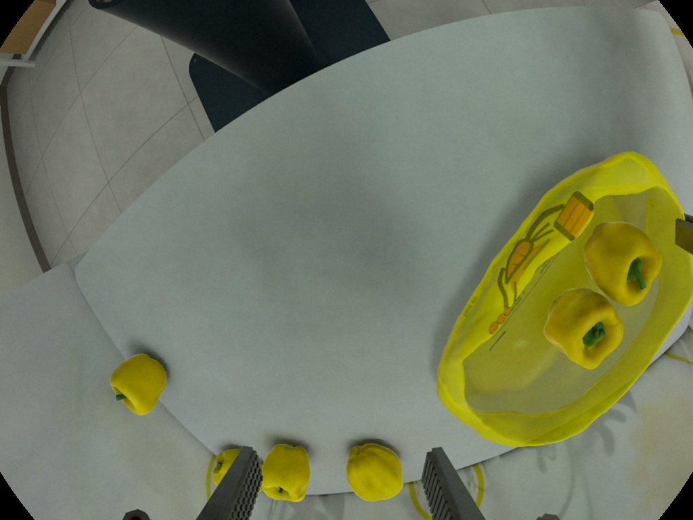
What distance along the pointing axis separates the jaws from the yellow pepper located at (139, 386), in centimeters?
About 13.4 cm
The distance from the gripper fingertips to pixel (453, 196) is what, in centimeters?
About 20.2 cm
What is the current distance between the fingertips and pixel (258, 282), in centimeters?
About 17.9 cm
sideways + vertical offset from gripper axis to pixel (130, 304)
(Unit: centimeters)
Left by 27.8 cm; up by 3.0 cm
Sideways distance, fingertips to the yellow pepper located at (139, 386), in centimeters?
Left by 25.5 cm
